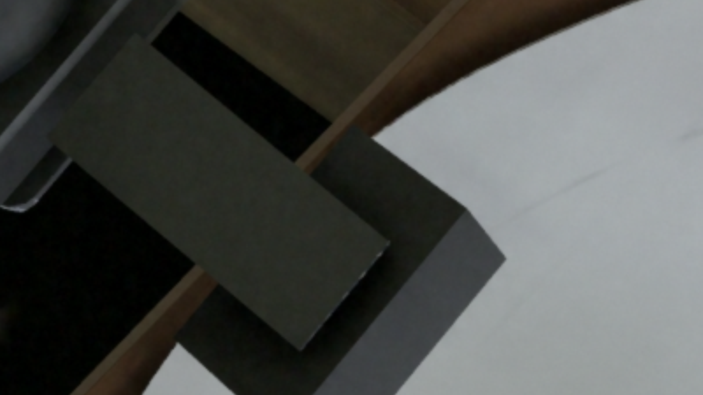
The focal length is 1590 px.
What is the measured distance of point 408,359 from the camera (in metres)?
0.242

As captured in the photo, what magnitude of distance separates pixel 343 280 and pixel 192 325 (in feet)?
0.086

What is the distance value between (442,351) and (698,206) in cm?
7.9

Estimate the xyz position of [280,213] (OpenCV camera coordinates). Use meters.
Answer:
(-0.010, 0.002, 0.227)

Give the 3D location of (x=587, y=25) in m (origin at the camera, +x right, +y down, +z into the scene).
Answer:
(0.054, -0.039, 0.362)

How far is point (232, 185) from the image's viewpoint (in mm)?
228

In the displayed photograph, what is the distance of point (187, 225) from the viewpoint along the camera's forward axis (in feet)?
0.746

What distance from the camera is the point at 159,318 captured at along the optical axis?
1.428 ft

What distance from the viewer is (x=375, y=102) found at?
38.9cm

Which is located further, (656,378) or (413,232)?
(656,378)

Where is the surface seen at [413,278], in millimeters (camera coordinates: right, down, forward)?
(9, 12, 229)

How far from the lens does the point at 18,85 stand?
0.805 feet

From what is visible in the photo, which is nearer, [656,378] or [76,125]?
[76,125]

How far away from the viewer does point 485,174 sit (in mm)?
386

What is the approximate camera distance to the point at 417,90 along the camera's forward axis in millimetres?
385

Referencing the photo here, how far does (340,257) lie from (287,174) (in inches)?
0.56

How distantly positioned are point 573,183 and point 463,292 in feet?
0.477

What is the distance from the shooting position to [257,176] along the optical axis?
22.8 centimetres

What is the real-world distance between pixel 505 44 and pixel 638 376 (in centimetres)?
9.5
